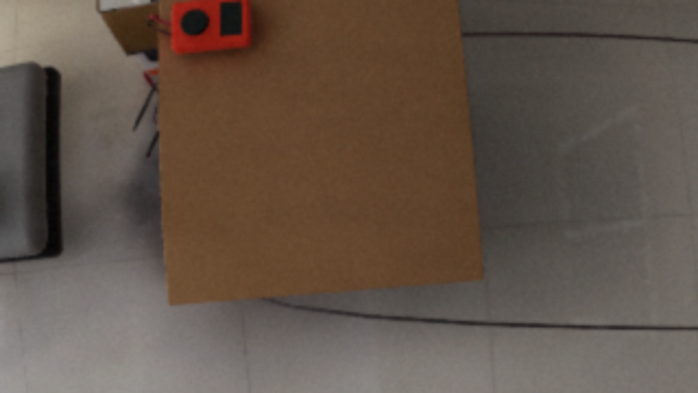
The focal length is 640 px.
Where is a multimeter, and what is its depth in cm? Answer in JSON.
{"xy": [201, 33], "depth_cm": 93.8}
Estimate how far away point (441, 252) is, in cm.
101.8
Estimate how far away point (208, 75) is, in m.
0.972
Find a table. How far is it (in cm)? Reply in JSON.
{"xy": [380, 125], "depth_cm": 100.5}
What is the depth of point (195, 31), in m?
0.931
